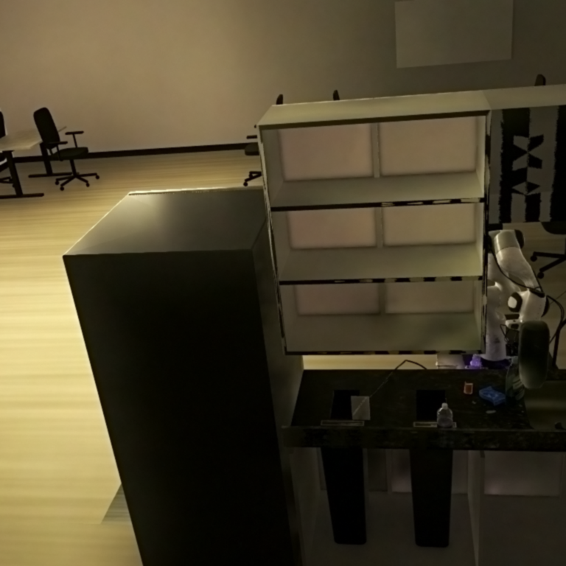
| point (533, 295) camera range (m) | 2.94 |
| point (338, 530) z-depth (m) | 3.49 |
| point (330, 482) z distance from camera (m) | 3.36 |
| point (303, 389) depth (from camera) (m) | 3.45 |
